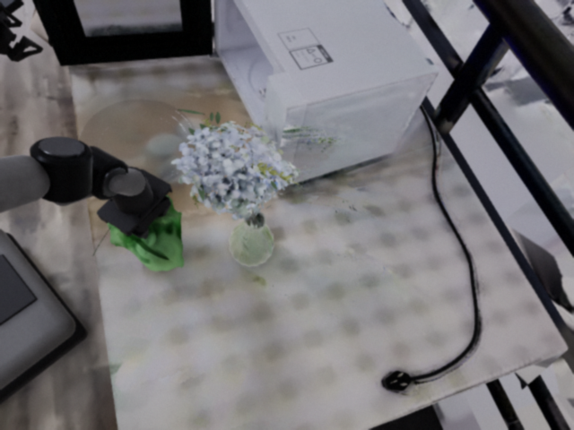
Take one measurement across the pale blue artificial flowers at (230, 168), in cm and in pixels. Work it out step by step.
Physical size ≈ 17.0 cm
Endpoints: (188, 128), (265, 202)
Size in the image = √((265 - 188)² + (202 - 128)²) = 107 px
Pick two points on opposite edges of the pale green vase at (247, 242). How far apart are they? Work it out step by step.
Physical size ≈ 8.6 cm
Endpoints: (229, 251), (272, 232)
Size in the image = √((272 - 229)² + (251 - 232)²) = 47 px
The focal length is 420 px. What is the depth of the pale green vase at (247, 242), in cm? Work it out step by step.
Distance from the camera = focal length · physical size / size in the image = 420 · 8.6 / 47 = 76.9 cm
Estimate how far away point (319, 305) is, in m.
0.803
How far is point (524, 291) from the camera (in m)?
0.877
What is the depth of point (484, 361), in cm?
79.4
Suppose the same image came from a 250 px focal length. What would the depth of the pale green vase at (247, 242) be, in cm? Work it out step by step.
Distance from the camera = focal length · physical size / size in the image = 250 · 8.6 / 47 = 45.7 cm
